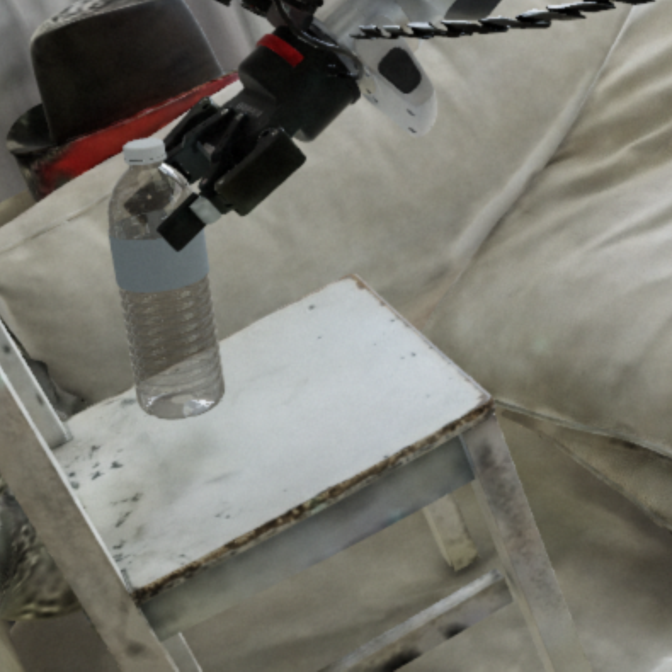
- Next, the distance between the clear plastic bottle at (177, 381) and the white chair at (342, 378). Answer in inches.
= 4.8
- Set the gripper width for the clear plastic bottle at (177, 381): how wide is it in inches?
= 2.4
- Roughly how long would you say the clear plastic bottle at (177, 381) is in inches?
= 7.1
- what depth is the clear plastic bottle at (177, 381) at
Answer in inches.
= 39.0
